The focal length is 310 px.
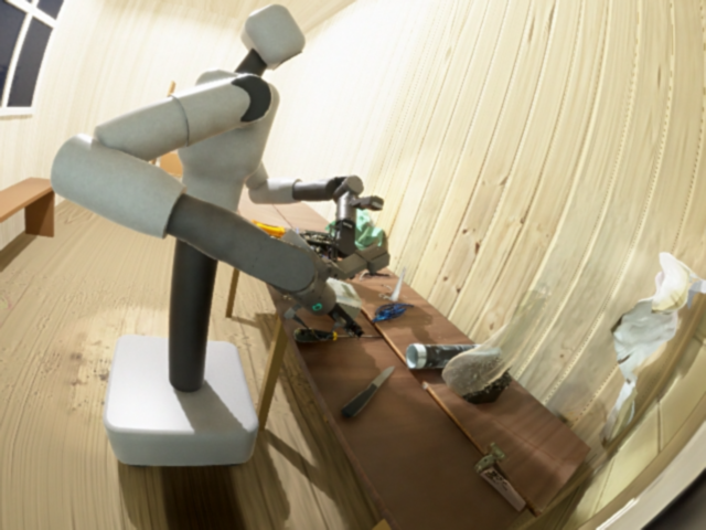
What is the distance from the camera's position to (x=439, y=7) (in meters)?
0.984

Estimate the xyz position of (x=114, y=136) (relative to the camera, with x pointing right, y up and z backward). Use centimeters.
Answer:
(-30.3, 16.3, -28.1)

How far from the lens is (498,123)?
794 mm

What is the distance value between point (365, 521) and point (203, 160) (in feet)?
4.350

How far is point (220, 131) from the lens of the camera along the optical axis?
430 millimetres

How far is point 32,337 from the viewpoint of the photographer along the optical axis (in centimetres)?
86.9

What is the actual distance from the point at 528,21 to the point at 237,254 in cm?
110.8

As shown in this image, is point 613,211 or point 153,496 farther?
point 153,496

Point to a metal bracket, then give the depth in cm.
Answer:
(494,449), 43.2 cm

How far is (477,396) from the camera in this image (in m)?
0.534

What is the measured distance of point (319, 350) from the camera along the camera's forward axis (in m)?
0.539

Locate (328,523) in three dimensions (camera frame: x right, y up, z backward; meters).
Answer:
(-0.093, -0.965, -0.854)

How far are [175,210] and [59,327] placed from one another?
1.518 m

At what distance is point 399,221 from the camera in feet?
3.687

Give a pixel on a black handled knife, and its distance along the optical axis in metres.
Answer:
(357, 402), 0.428 metres

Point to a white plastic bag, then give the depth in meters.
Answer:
(632, 336), 0.396 meters

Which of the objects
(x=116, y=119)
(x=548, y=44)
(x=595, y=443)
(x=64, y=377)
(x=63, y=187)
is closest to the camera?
(x=63, y=187)

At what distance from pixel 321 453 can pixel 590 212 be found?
49.70 inches

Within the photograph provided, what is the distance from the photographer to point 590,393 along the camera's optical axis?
50.3 centimetres

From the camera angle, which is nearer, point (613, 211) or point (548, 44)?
point (613, 211)
